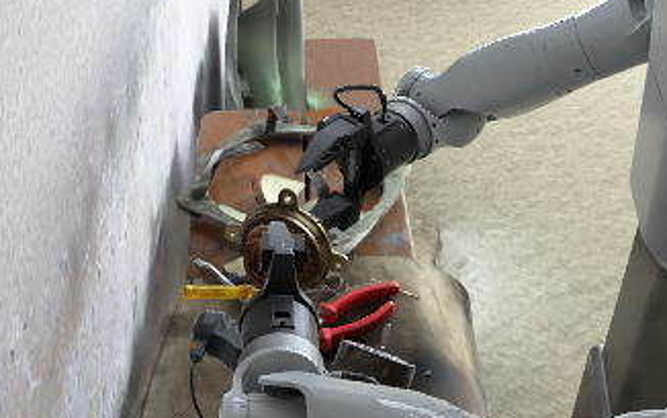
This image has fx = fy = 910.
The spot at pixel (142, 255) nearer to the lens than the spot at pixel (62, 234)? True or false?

False

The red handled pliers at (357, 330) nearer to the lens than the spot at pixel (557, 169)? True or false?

True

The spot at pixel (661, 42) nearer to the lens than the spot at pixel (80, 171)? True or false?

True

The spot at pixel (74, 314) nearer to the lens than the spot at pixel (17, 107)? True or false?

False

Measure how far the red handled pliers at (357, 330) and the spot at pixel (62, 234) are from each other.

462 mm

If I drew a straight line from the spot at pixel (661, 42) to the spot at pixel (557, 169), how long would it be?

1576 mm

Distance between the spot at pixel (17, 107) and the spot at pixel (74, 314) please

261 mm

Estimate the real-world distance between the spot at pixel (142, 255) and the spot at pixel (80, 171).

347 mm

